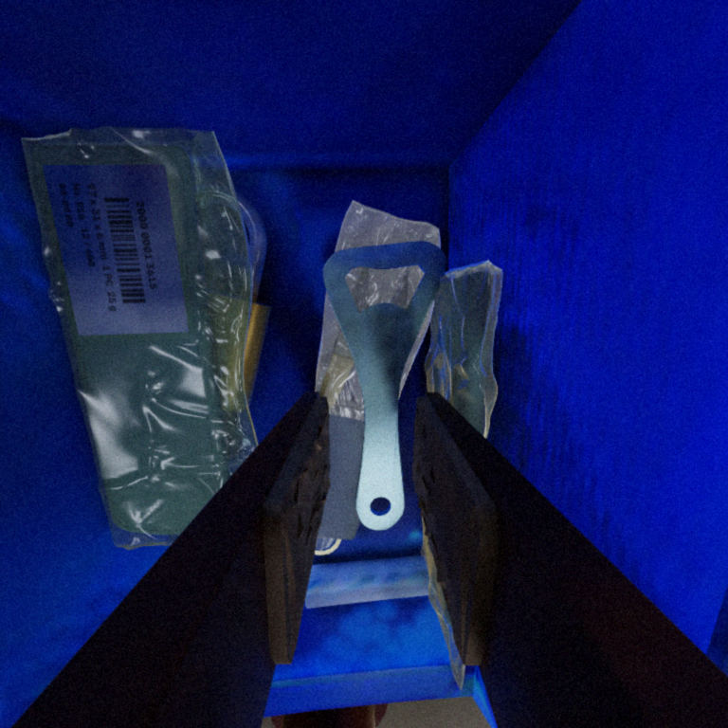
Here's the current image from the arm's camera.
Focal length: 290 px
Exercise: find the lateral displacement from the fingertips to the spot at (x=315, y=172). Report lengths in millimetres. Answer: 16 mm left, roughly.
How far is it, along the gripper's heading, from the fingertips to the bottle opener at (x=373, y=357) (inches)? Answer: Estimated 0.7 in.
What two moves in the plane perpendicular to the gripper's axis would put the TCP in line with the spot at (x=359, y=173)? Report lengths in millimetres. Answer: Go 3 mm left and 69 mm up.
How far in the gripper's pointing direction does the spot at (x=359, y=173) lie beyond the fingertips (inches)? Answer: Around 1.1 in to go.
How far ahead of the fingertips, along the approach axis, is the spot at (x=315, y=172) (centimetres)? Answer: 2.7 cm ahead.
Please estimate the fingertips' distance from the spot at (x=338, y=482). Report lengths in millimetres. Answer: It's 31 mm.
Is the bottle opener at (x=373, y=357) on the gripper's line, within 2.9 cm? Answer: yes
